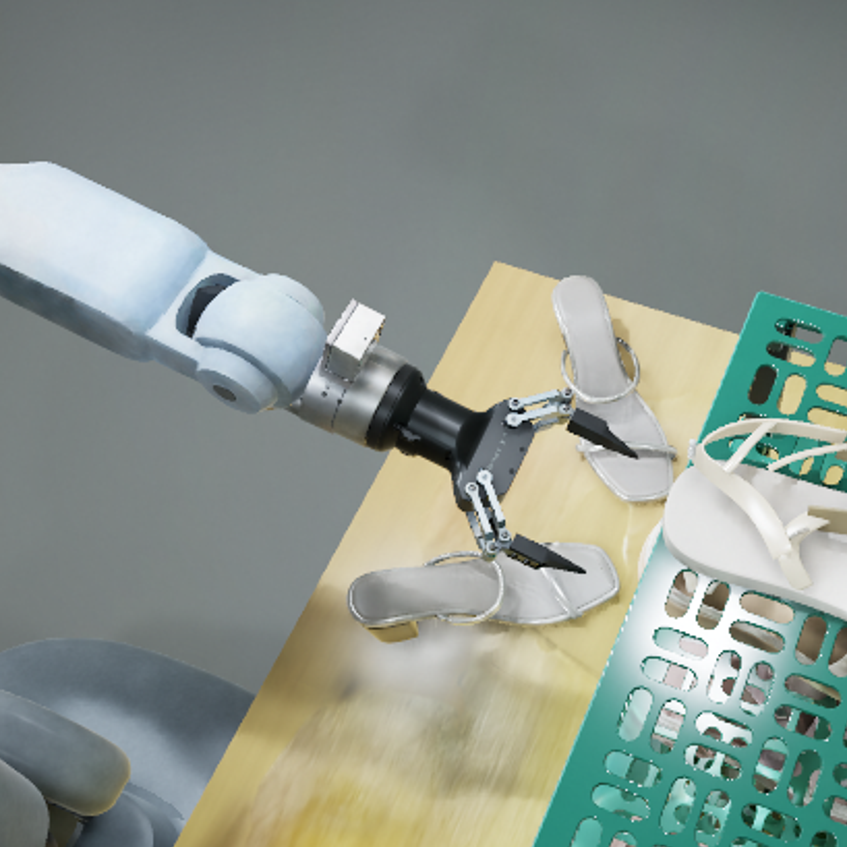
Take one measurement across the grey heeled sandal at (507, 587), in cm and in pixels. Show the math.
Actual span: about 27.1 cm
Edge pixels: (348, 605), (618, 576)
Span in the image = sqrt((618 - 348)^2 + (605 - 576)^2) = 272 px
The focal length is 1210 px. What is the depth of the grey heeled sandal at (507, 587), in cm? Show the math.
Distance = focal length * actual span / span in the image = 1210 * 27.1 / 272 = 120.6 cm
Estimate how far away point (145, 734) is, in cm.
131.6
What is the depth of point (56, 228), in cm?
88.2
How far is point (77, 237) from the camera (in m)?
0.881
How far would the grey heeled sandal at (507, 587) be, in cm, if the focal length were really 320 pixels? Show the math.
Distance = focal length * actual span / span in the image = 320 * 27.1 / 272 = 31.9 cm
